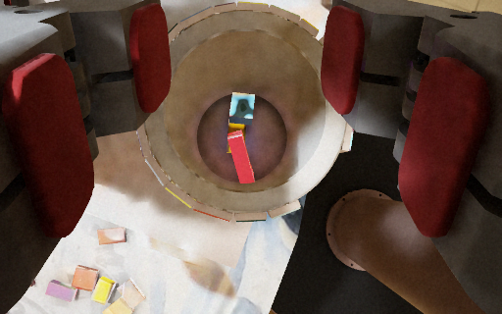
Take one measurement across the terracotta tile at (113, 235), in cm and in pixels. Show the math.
Actual size ~ 2.3 cm
Opposite edges: (98, 237), (126, 234)
Size in pixels = sqrt((126 - 98)**2 + (237 - 234)**2) = 28 px
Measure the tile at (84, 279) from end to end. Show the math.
Actual size ~ 1.9 cm
Opposite edges: (82, 289), (88, 266)
Size in pixels = sqrt((88 - 82)**2 + (289 - 266)**2) = 24 px
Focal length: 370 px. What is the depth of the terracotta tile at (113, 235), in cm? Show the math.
Depth = focal length * actual size / size in pixels = 370 * 2.3 / 28 = 30.4 cm
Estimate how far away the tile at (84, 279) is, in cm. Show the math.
Depth = focal length * actual size / size in pixels = 370 * 1.9 / 24 = 29.3 cm
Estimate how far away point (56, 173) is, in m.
0.063
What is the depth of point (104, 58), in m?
0.099
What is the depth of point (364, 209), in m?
0.747
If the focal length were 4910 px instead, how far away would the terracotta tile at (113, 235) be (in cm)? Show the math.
Depth = focal length * actual size / size in pixels = 4910 * 2.3 / 28 = 403.3 cm
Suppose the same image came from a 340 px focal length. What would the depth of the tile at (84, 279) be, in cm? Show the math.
Depth = focal length * actual size / size in pixels = 340 * 1.9 / 24 = 26.9 cm
